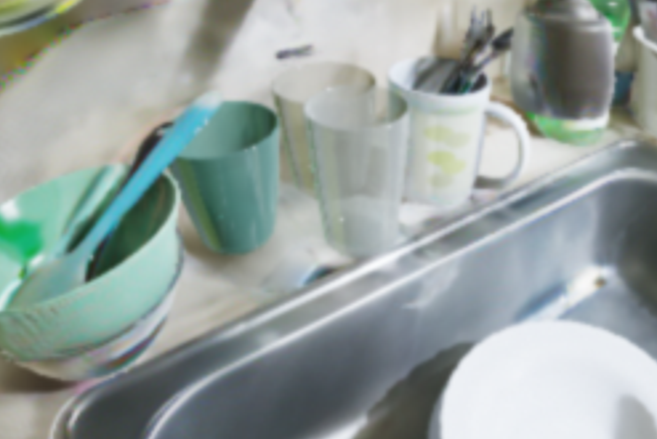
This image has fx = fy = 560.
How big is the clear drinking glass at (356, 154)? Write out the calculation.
True span ≈ 12.4 cm
Opposite edges: (356, 85), (356, 257)
Span in pixels = 257 - 85 = 172 px
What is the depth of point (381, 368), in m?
0.432
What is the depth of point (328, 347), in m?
0.389
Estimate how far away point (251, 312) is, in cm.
37.9
